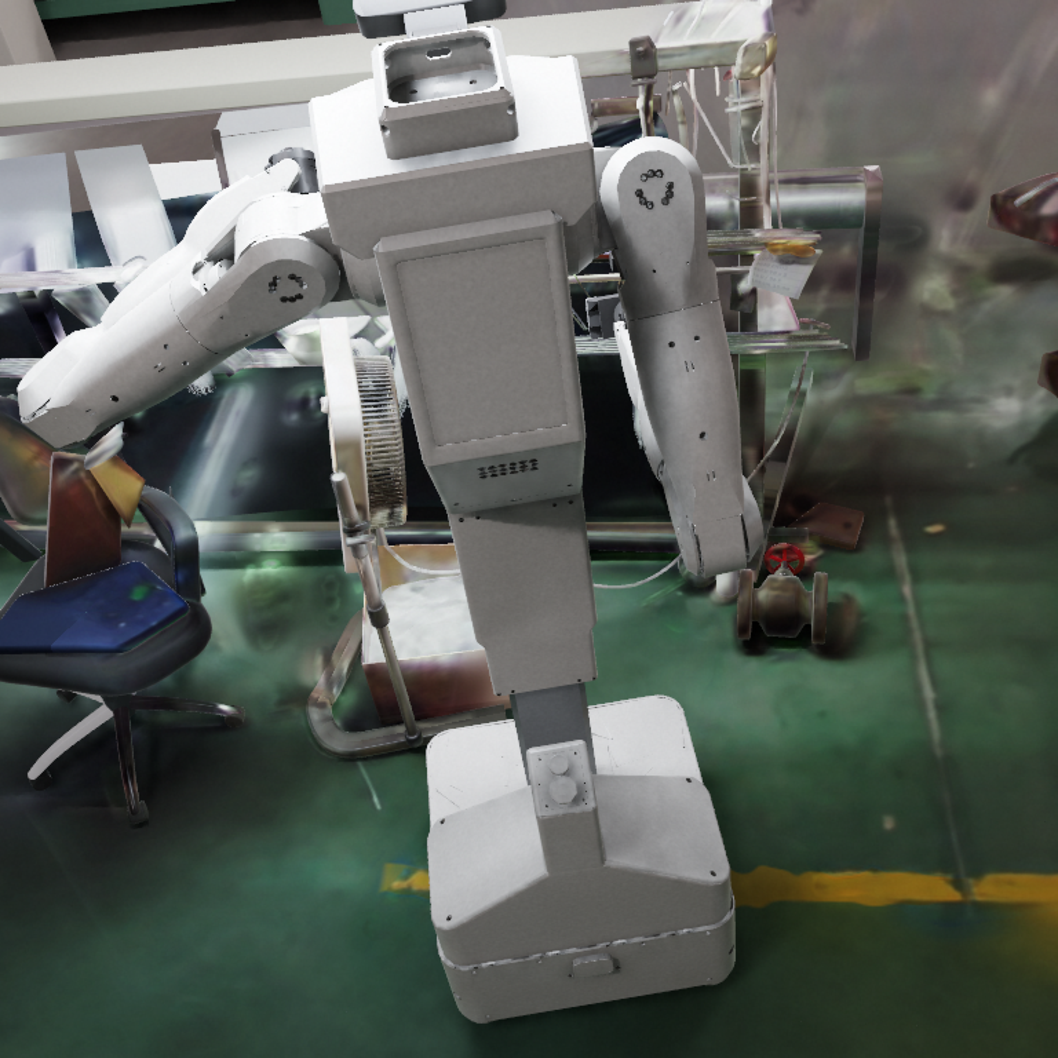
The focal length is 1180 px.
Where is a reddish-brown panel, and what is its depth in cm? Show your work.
Pixel: (83, 484)
Endpoints: (48, 502), (136, 507)
Apparent size = √((136 - 48)² + (507 - 502)²) = 88 px
Actual size ≈ 18.0 cm
Distance from the camera = focal length × actual size / apparent size = 1180 × 18.0 / 88 = 241.4 cm
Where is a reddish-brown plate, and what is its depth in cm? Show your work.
Pixel: (838, 533)
Endpoints: (800, 516), (859, 531)
Apparent size = √((859 - 800)² + (531 - 516)²) = 61 px
Actual size ≈ 14.7 cm
Distance from the camera = focal length × actual size / apparent size = 1180 × 14.7 / 61 = 284.4 cm
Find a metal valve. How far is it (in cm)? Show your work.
Pixel: (781, 616)
Endpoints: (738, 589), (827, 594)
Apparent size = √((827 - 738)² + (594 - 589)²) = 89 px
Actual size ≈ 19.0 cm
Distance from the camera = focal length × actual size / apparent size = 1180 × 19.0 / 89 = 251.9 cm
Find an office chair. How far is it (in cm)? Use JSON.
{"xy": [91, 670], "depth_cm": 231.3}
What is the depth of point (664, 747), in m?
2.207
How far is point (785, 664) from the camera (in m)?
2.624
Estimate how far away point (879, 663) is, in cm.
259.5
